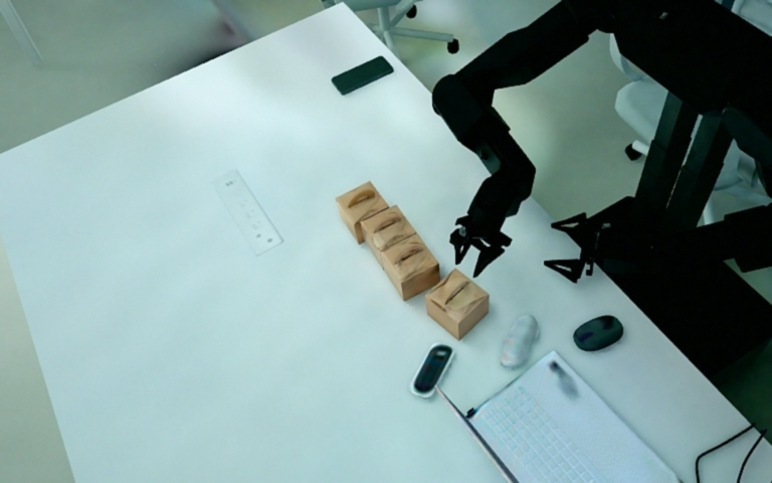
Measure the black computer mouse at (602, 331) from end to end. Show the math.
Real span: about 10.4 cm
Edge pixels: (576, 345), (621, 322)
Span in pixels = sqrt((621 - 576)^2 + (345 - 322)^2) = 51 px
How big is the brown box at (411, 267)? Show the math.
Real span: about 12.3 cm
Edge pixels: (398, 242), (424, 290)
Span in pixels = sqrt((424 - 398)^2 + (290 - 242)^2) = 55 px
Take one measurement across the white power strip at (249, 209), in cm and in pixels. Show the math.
Real span: about 7.9 cm
Edge pixels: (233, 220), (260, 203)
Span in pixels = sqrt((260 - 233)^2 + (220 - 203)^2) = 32 px
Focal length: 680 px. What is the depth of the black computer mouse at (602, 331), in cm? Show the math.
Depth = focal length * real span / span in pixels = 680 * 10.4 / 51 = 138.7 cm
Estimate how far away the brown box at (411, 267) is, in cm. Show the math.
Depth = focal length * real span / span in pixels = 680 * 12.3 / 55 = 152.1 cm
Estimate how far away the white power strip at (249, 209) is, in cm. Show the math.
Depth = focal length * real span / span in pixels = 680 * 7.9 / 32 = 167.9 cm
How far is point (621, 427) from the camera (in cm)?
129.2
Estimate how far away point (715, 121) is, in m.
1.33
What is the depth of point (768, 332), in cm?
190.4
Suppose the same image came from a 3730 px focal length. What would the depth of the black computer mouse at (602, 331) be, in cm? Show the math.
Depth = focal length * real span / span in pixels = 3730 * 10.4 / 51 = 760.6 cm
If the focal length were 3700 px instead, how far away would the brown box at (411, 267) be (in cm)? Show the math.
Depth = focal length * real span / span in pixels = 3700 * 12.3 / 55 = 827.5 cm
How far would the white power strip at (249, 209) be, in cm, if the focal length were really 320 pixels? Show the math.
Depth = focal length * real span / span in pixels = 320 * 7.9 / 32 = 79.0 cm
